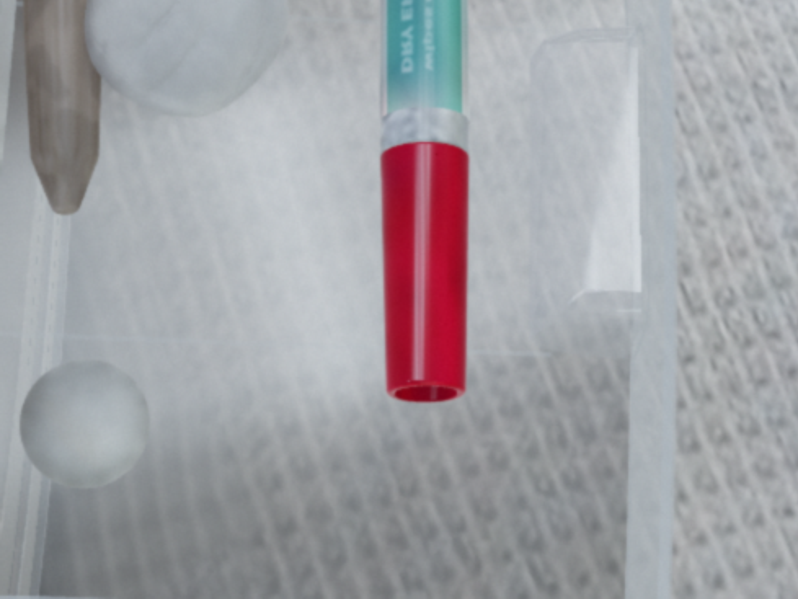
the white ball at pixel (79, 431) width (real) ... 0.025 m
